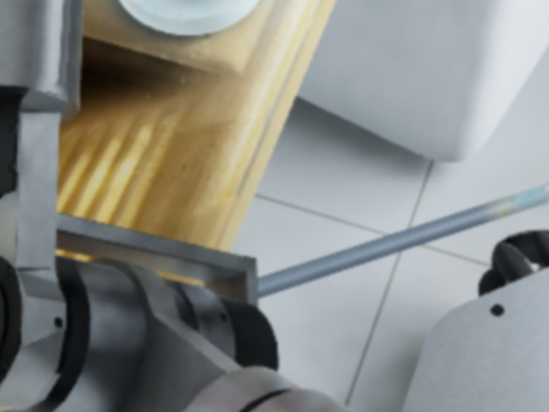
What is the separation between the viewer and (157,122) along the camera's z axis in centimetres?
92.0

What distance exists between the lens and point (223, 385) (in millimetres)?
538

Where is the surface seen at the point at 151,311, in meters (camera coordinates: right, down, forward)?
(-0.046, 0.040, 0.591)

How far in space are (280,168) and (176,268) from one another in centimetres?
124.9

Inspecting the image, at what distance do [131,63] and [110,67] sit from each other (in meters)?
0.015

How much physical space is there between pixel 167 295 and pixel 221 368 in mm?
55

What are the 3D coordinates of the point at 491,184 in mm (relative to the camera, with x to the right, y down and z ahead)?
(259, -26, 1891)

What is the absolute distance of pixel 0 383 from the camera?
0.558 meters

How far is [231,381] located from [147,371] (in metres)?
0.057

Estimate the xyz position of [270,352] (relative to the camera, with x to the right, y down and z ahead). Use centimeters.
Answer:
(-0.2, 6.0, 64.1)

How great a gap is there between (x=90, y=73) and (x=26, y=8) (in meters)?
0.354

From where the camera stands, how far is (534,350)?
1.416 meters

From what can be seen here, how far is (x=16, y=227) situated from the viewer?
569mm

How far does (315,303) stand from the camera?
1805 mm

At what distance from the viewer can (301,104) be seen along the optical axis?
6.396 ft

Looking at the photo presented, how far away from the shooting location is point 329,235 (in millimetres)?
1852

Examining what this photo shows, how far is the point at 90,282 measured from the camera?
0.583 meters
